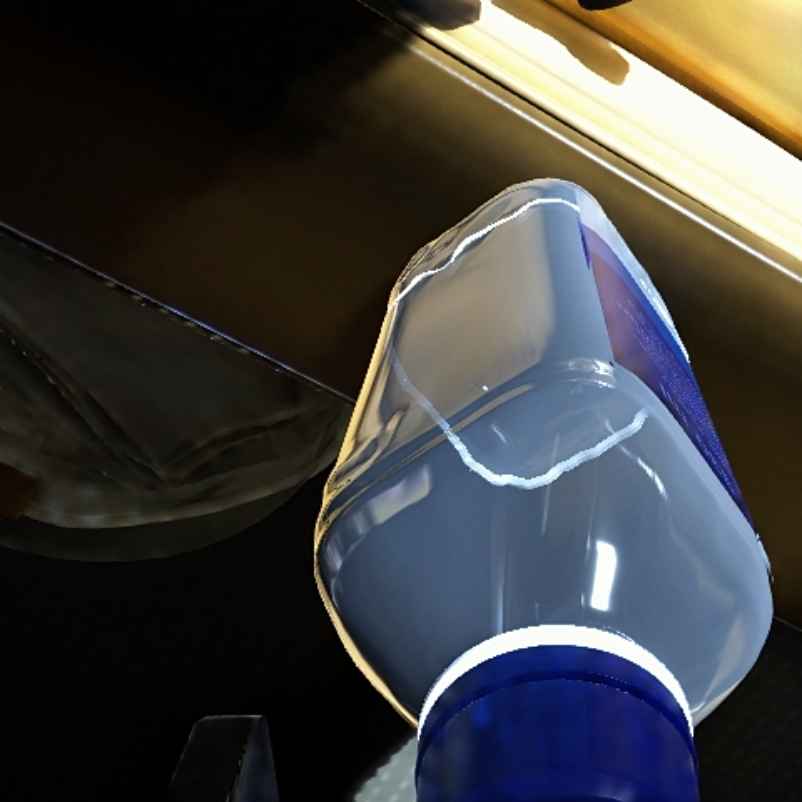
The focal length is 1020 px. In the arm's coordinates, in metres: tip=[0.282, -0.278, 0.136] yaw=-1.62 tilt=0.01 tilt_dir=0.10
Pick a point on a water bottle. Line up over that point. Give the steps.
Water bottle: at (550, 468)
Spot straight below the gripper: (554, 332)
Offset right in the image: about -0.002 m
Offset up in the image: about 0.021 m, after correcting for the viewing angle (in raw pixels, the point is below the landing spot)
Image right, in the arm's axes = (cos(yaw), sin(yaw)) = (cos(-1.62), sin(-1.62)) = (-0.049, -0.999)
Image up, in the arm's axes = (-sin(yaw), cos(yaw)) = (0.999, -0.049)
Move = offset right * image right + offset up * image up = -0.002 * (-0.049, -0.999) + 0.021 * (0.999, -0.049) = (0.021, 0.001) m
New position = tip + move = (0.282, -0.278) + (0.021, 0.001) = (0.303, -0.277) m
Length of the move = sqrt(0.021^2 + 0.001^2) = 0.021 m
Lined up already (within 0.02 m)? 0.021 >= 0.02, so no
